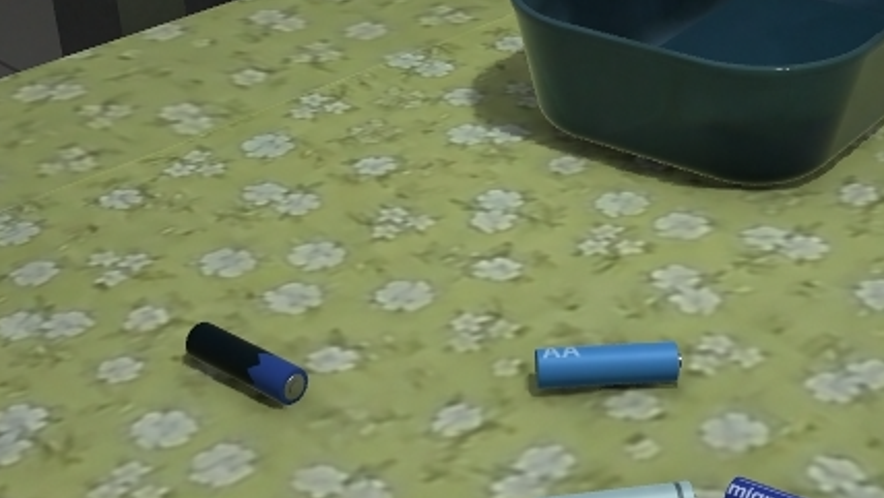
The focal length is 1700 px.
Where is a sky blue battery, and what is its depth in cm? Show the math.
Location: (554, 368)
Endpoints: (535, 368), (681, 360)
Size in the image = sqrt((681 - 535)**2 + (368 - 360)**2) = 146 px
True size ~ 5.0 cm
Depth = focal length * true size / size in the image = 1700 * 5.0 / 146 = 58.2 cm
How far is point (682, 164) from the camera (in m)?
0.713
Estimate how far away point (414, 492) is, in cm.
54.6
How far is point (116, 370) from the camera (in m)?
0.607
